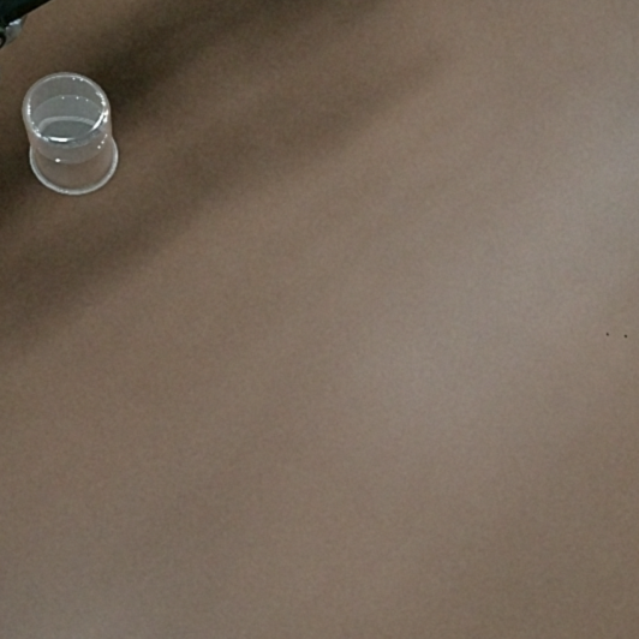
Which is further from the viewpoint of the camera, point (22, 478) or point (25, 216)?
point (25, 216)

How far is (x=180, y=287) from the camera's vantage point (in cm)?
48.0

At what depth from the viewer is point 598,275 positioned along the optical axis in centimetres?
53.8

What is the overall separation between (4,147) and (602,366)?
0.383 meters

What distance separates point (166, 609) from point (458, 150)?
324 millimetres

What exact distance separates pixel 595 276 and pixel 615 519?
15.0cm

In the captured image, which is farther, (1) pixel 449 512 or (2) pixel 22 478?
(1) pixel 449 512

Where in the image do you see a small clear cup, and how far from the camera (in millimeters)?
[58,114], 427 millimeters

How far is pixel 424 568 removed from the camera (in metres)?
0.470

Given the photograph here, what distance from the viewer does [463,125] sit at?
0.545 metres

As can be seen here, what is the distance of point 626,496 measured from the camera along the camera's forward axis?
50.4cm

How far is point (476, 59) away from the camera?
1.837 feet

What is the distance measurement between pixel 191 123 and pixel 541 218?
0.232 m

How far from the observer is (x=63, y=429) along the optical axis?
0.449m

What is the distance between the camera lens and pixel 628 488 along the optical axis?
0.506m

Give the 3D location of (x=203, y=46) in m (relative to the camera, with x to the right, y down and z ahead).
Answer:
(-0.073, -0.173, 0.521)

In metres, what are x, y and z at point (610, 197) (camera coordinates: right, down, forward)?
(0.196, -0.082, 0.554)

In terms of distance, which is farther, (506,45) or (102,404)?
(506,45)
